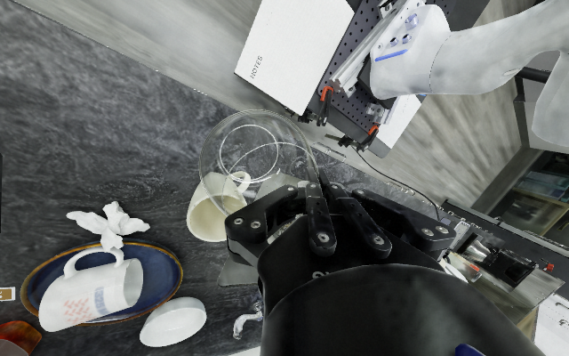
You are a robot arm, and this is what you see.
The scene depth at the white bowl at pixel (171, 319) is 449mm.
Between the crumpled paper napkin at pixel (108, 234) and the surface at (25, 94), the one closer to the camera is the surface at (25, 94).
Out of the white mug at pixel (92, 300) and the surface at (374, 126), the one further from the camera is the surface at (374, 126).
In terms of distance to the camera, between the surface at (172, 209) and the surface at (68, 157) the larger belongs to the surface at (172, 209).
In camera coordinates, the surface at (436, 91) has a depth of 358mm.
The distance from the white mug at pixel (92, 300) to the white bowl at pixel (171, 319) is 268mm.
From the camera's viewpoint, the farther of the surface at (555, 36) and the surface at (33, 289) is the surface at (33, 289).
